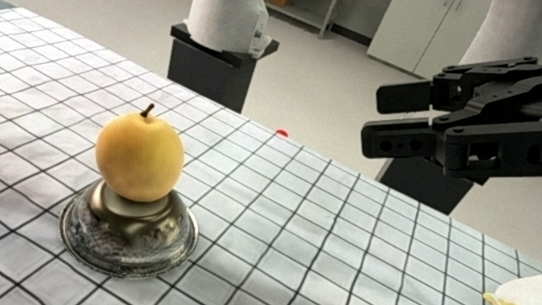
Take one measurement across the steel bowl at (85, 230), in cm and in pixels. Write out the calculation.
True span ~ 13.3 cm
Opposite edges: (58, 220), (197, 240)
Span in the image = sqrt((197 - 58)**2 + (240 - 220)**2) = 140 px
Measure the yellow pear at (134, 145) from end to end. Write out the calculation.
True span ~ 7.5 cm
Opposite edges: (120, 116), (160, 197)
Span in the image = sqrt((160 - 120)**2 + (197 - 116)**2) = 90 px
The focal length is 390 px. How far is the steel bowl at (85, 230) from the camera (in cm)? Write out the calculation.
Depth = focal length * true span / span in the image = 390 * 13.3 / 140 = 37.0 cm
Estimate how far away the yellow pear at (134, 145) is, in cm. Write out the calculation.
Depth = focal length * true span / span in the image = 390 * 7.5 / 90 = 32.5 cm
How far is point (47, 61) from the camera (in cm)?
59.0
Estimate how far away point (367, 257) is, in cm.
45.7
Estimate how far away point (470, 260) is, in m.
0.51
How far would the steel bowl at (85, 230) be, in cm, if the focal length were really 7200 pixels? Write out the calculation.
Depth = focal length * true span / span in the image = 7200 * 13.3 / 140 = 684.0 cm
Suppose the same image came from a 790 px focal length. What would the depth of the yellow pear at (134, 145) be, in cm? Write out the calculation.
Depth = focal length * true span / span in the image = 790 * 7.5 / 90 = 65.8 cm
